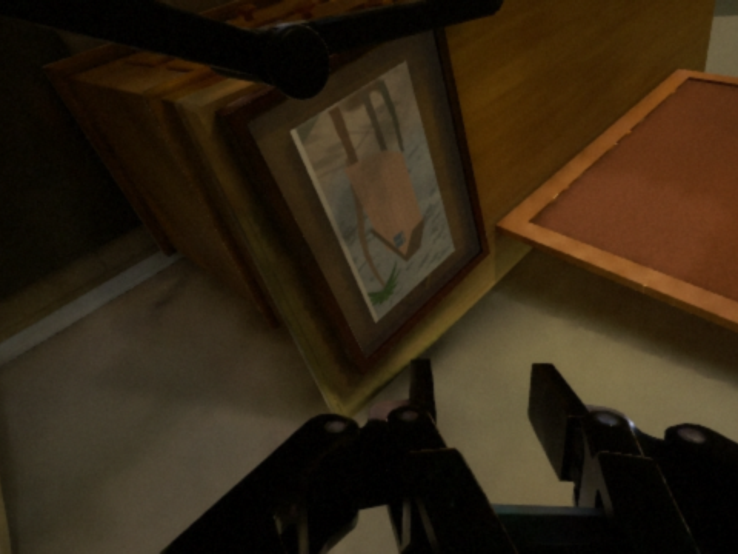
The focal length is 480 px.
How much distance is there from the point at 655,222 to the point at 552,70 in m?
0.306

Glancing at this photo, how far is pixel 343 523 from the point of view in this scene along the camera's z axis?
0.382 feet

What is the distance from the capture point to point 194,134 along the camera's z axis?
1.513ft

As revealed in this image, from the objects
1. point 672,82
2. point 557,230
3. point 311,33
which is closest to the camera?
point 311,33

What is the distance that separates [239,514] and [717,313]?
0.694m

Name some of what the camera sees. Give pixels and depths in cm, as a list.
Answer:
- pinboard [698, 226]: 72.3 cm

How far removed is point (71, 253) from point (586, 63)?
1.214 meters

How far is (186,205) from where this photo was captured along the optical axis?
895 millimetres

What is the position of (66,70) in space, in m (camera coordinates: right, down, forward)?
(-0.609, -0.419, 1.009)

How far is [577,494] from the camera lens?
0.124 meters

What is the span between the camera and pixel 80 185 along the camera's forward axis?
3.822ft

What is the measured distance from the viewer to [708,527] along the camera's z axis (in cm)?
11.1

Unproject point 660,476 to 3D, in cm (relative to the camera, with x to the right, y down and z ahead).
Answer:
(5.7, 3.9, 9.0)

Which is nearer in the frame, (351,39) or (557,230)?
(351,39)

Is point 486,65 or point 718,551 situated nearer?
point 718,551

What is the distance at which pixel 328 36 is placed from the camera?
26.6cm

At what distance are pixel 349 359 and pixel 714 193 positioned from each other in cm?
67.5

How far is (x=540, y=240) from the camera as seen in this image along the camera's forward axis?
2.477 feet
